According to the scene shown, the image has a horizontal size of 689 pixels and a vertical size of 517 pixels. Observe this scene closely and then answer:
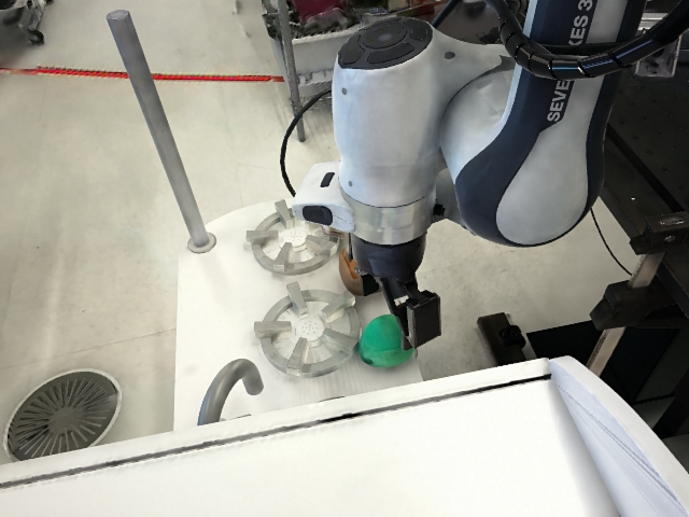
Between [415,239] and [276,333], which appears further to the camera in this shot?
[276,333]

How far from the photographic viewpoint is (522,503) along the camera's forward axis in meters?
0.23

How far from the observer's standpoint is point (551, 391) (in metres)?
0.26

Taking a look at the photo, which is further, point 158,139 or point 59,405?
point 59,405

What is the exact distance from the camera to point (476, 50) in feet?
1.42

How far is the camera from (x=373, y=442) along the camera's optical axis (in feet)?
0.81

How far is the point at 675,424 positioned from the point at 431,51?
0.92m

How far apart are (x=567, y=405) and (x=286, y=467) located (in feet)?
0.41

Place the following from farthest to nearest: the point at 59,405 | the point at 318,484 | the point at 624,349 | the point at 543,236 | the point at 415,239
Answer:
the point at 59,405 → the point at 624,349 → the point at 415,239 → the point at 543,236 → the point at 318,484

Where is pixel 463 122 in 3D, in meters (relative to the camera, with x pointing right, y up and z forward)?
(0.087, 0.100, 0.420)

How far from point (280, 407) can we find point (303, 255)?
0.24 m

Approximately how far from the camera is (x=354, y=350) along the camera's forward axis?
705 mm

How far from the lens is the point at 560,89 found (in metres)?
0.34

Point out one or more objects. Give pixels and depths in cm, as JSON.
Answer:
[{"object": "tap spout", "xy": [240, 365], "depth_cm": 54.2}]

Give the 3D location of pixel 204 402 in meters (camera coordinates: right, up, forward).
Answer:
(-0.126, -0.129, 0.513)

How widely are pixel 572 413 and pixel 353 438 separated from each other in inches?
3.75

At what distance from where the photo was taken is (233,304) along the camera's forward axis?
0.79 meters

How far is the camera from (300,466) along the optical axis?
0.24 m
